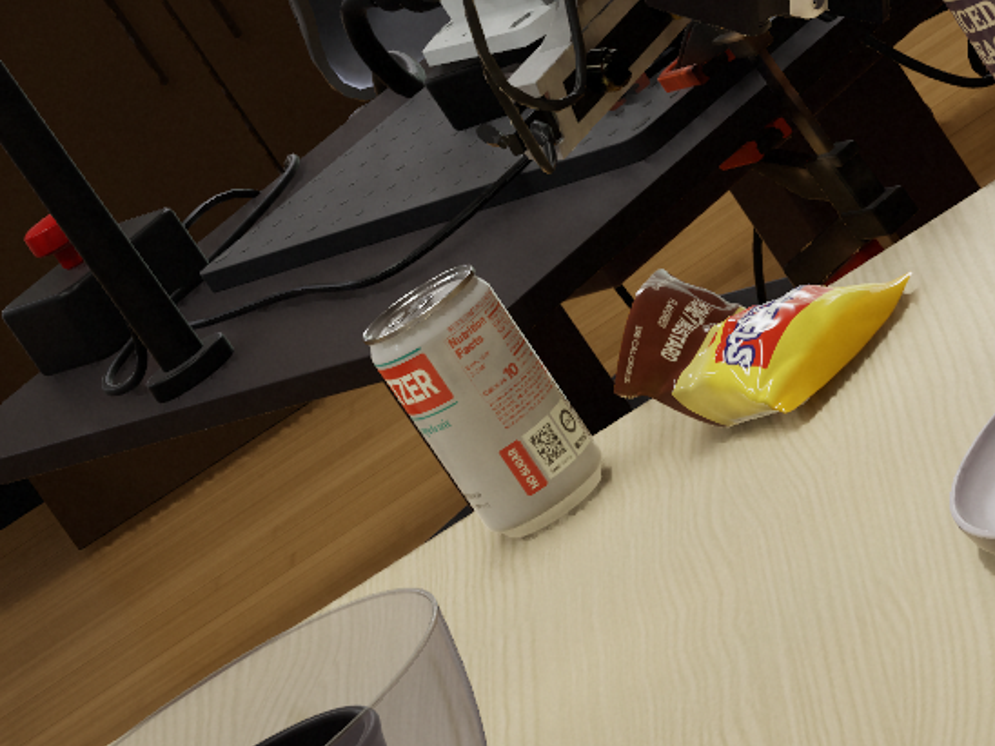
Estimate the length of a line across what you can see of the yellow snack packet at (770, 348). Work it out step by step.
Real span ~ 9.8 cm
Endpoints: (621, 347), (858, 350)
Apparent span = sqrt((858 - 621)**2 + (350 - 347)**2) = 237 px
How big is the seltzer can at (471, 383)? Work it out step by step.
Real span ~ 11.6 cm
Endpoints: (409, 292), (562, 515)
Apparent span = sqrt((562 - 409)**2 + (515 - 292)**2) = 270 px
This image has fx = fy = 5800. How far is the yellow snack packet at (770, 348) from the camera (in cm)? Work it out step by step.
Depth = focal length * real span / apparent span = 5800 * 9.8 / 237 = 239.8 cm
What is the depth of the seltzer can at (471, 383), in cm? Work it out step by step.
Depth = focal length * real span / apparent span = 5800 * 11.6 / 270 = 249.2 cm
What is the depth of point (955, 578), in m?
2.010
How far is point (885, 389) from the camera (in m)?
2.283
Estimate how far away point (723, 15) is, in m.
2.428
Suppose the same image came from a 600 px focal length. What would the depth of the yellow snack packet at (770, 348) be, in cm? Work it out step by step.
Depth = focal length * real span / apparent span = 600 * 9.8 / 237 = 24.8 cm
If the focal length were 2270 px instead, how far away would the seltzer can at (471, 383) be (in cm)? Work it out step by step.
Depth = focal length * real span / apparent span = 2270 * 11.6 / 270 = 97.5 cm
